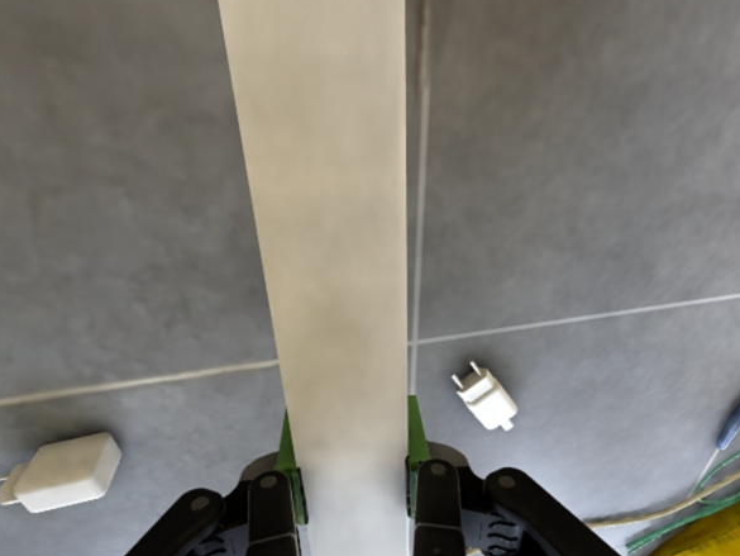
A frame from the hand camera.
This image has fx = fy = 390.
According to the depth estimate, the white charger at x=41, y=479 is 0.251 meters from the camera.
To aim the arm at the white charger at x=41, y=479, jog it 0.200 meters to the left and 0.094 meters down.
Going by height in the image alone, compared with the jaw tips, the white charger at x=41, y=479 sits lower.
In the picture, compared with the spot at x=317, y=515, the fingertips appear higher.
